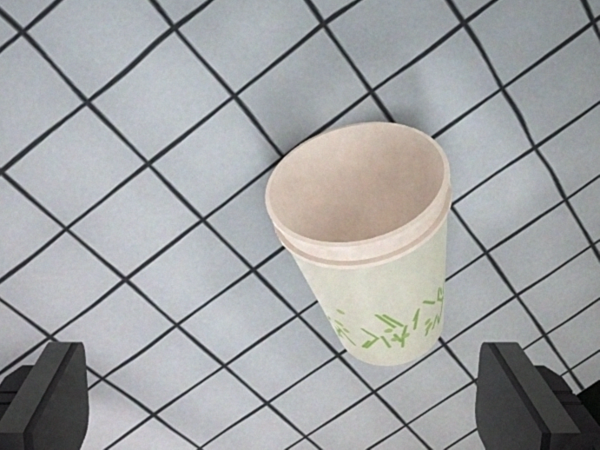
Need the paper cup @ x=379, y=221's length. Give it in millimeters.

Around 102 mm long.

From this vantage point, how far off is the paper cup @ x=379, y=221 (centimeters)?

The depth is 35.5 cm.

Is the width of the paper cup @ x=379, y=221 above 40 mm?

Yes.

